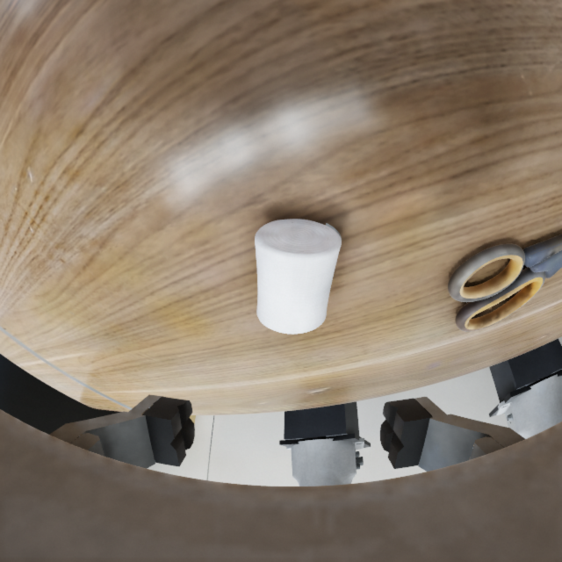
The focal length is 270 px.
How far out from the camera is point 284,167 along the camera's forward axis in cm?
9.8

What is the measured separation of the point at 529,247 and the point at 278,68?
6.29 inches

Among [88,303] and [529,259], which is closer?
[529,259]

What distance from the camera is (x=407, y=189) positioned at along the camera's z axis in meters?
0.102

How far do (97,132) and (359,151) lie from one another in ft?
0.346

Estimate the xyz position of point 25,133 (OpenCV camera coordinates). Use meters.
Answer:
(-0.120, -0.070, 0.074)

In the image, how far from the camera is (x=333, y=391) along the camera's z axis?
10.77 inches

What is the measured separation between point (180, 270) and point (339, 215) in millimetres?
88

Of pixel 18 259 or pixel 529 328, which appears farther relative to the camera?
pixel 529 328

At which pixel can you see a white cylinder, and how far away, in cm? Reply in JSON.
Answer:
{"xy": [305, 257], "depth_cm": 9.8}

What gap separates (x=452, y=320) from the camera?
17.3 centimetres

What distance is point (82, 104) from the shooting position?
72 mm

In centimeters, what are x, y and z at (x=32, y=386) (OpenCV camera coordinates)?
(-143.7, 61.1, 102.8)

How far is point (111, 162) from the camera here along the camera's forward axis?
9.4 cm

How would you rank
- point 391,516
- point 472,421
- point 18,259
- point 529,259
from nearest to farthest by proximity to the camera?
point 391,516
point 472,421
point 529,259
point 18,259

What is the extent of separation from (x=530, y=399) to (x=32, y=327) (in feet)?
2.626

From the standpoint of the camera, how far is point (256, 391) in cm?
27.8

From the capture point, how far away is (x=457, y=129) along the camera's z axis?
0.079 meters
